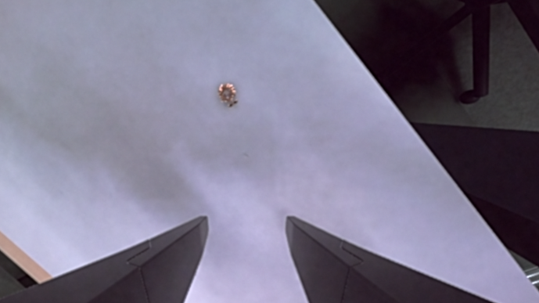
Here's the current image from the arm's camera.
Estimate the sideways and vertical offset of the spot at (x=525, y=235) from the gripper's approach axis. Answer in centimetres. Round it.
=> It's 38 centimetres right and 10 centimetres down.
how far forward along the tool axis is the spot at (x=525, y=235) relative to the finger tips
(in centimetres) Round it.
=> 12 centimetres along the approach axis.
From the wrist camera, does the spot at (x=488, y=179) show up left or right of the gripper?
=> From what I can see, right.
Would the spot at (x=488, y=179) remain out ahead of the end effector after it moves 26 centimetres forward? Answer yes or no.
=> No
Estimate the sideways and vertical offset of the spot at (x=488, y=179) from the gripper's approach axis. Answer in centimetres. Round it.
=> Move the gripper 38 centimetres right and 5 centimetres down.
